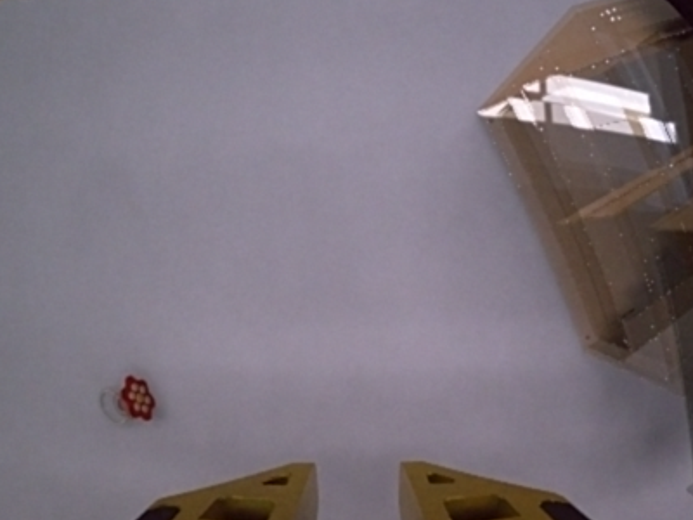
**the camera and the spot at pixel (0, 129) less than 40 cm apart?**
Yes.

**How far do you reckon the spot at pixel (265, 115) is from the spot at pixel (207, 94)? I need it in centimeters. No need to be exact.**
3 cm.

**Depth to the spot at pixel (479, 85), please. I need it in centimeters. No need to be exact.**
19 cm.

